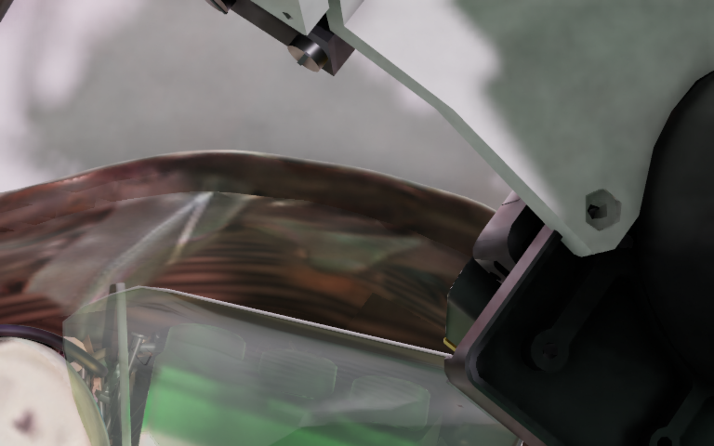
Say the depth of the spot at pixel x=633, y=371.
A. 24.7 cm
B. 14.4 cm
A.
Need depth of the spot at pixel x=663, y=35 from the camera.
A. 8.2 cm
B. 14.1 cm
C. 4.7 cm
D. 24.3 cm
D.
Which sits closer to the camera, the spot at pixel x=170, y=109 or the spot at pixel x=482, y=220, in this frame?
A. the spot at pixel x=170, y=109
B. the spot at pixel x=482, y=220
B.
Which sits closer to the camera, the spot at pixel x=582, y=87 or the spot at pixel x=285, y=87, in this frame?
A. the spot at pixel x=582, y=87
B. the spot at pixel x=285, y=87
A.
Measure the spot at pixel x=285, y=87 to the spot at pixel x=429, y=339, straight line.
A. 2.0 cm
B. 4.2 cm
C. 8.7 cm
C.
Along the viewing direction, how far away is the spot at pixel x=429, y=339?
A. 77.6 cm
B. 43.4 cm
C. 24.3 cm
B.
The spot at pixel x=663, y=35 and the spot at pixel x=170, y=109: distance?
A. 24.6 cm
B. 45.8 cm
A.
